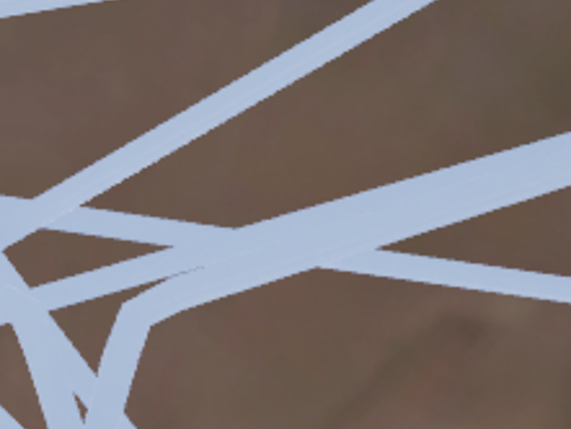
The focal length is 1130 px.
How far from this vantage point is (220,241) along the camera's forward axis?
0.182m

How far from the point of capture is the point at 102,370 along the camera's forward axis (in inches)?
5.62

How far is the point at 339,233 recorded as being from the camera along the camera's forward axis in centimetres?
13.8

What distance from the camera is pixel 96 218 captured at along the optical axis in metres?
0.181

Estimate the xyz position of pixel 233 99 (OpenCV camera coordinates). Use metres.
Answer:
(-0.008, -0.017, 0.168)

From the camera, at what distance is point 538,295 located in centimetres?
19.9

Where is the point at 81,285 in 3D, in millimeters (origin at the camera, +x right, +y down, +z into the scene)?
(-33, 12, 181)

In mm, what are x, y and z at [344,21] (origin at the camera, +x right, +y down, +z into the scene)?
(8, -28, 167)

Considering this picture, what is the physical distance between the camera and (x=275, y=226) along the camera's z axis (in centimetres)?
18.2

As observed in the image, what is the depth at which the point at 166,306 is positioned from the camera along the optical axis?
5.46 inches

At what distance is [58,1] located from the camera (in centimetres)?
12.0

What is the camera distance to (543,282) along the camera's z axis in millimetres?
198
